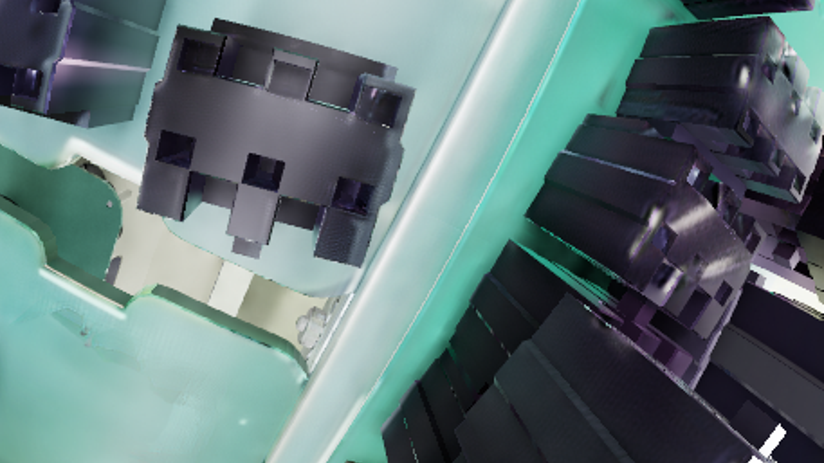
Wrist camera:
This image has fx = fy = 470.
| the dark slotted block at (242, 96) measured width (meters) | 0.11 |
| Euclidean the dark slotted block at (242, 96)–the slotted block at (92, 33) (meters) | 0.09 |
